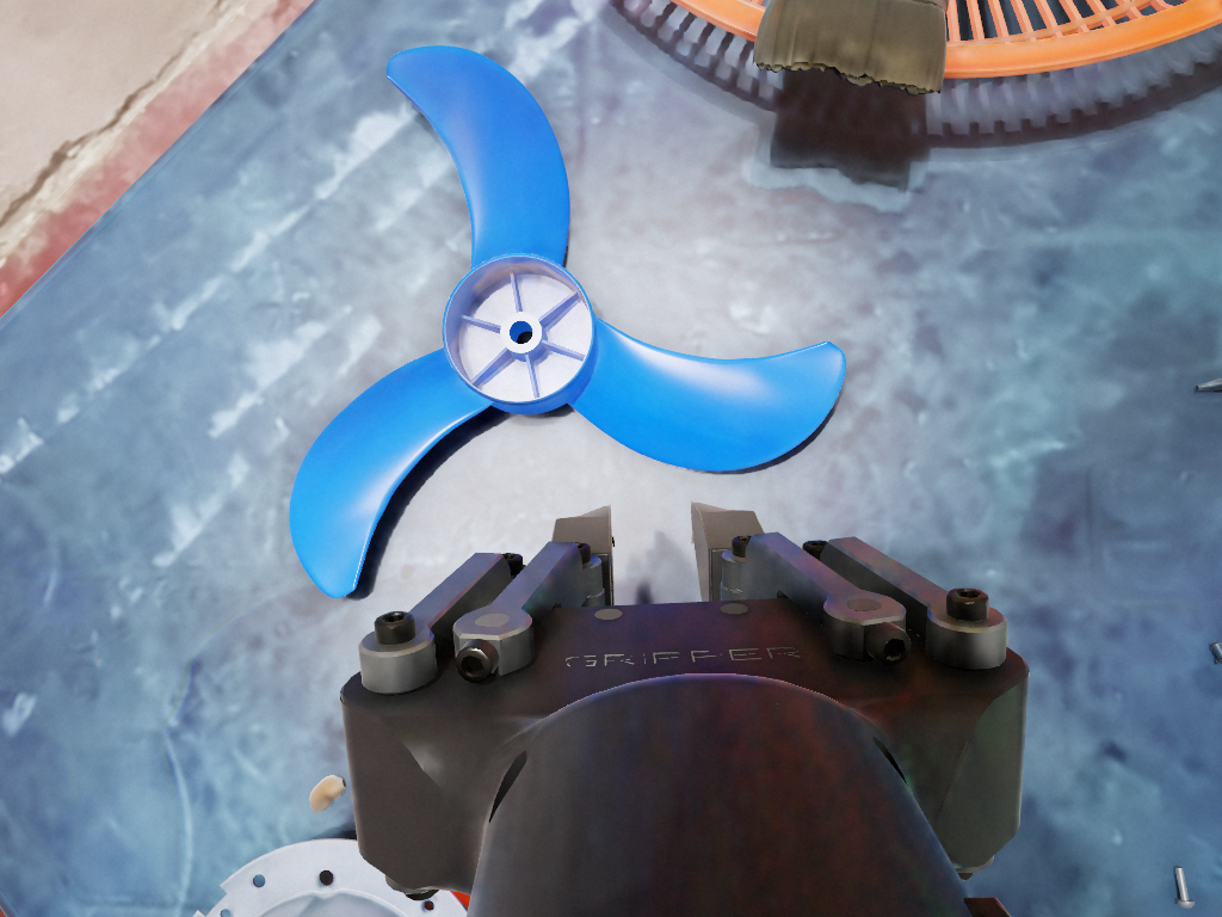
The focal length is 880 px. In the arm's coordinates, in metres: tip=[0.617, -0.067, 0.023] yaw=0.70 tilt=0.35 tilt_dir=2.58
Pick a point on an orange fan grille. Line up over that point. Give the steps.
Orange fan grille: at (1203, 16)
Going straight down, the gripper lands at: (663, 523)
Error right in the image ~ 0.160 m
Error up in the image ~ 0.132 m
Image right, in the arm's axes = (cos(yaw), sin(yaw)) = (cos(0.70), sin(0.70)) = (0.765, 0.644)
Image up, in the arm's axes = (-sin(yaw), cos(yaw)) = (-0.644, 0.765)
Move = error right * image right + error up * image up = 0.160 * (0.765, 0.644) + 0.132 * (-0.644, 0.765) = (0.037, 0.204) m
Goal = tip + move = (0.617, -0.067) + (0.037, 0.204) = (0.654, 0.137) m
Distance to move = sqrt(0.037**2 + 0.204**2) = 0.207 m
Lined up to begin with (within 0.02 m)? 0.207 >= 0.02, so no
